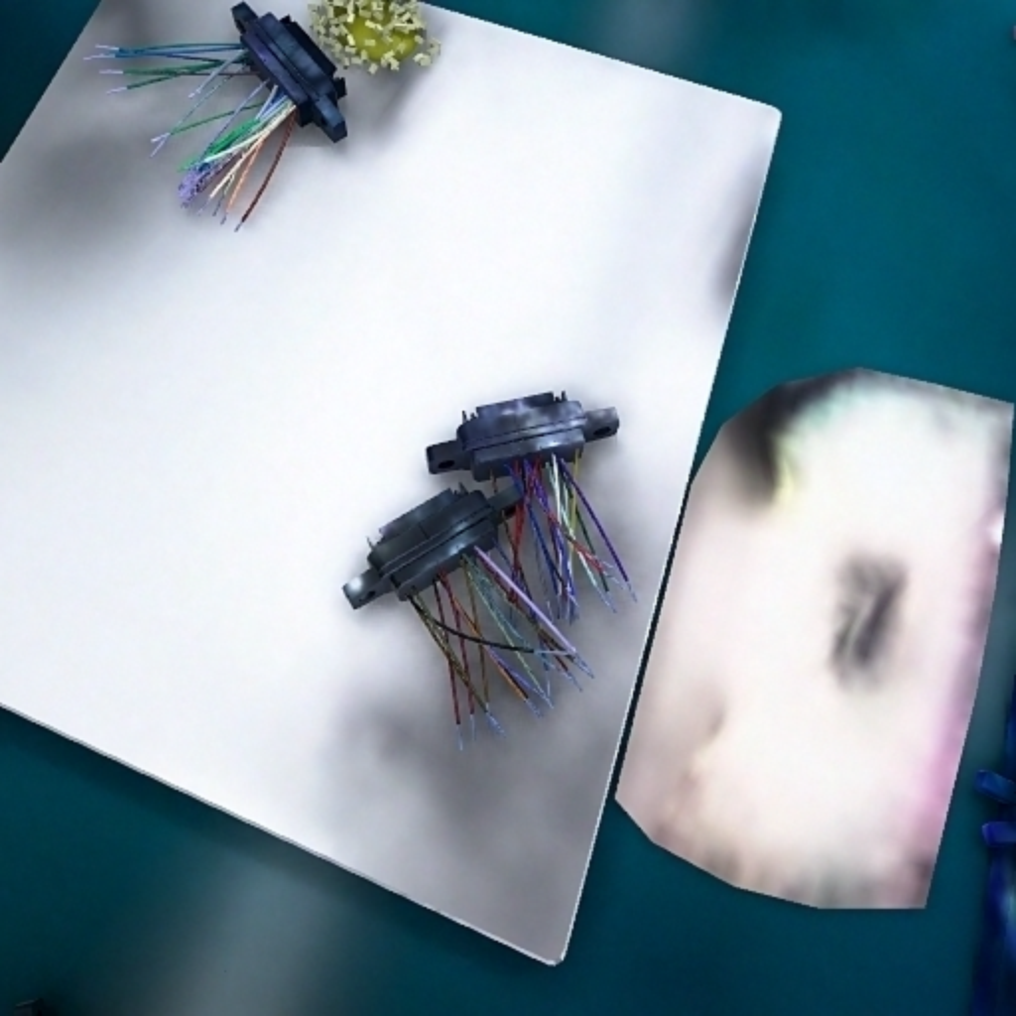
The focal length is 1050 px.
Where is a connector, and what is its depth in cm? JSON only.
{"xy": [270, 50], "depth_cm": 54.5}
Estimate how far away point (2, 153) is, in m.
0.58
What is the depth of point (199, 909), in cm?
47.2
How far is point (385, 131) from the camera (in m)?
0.56
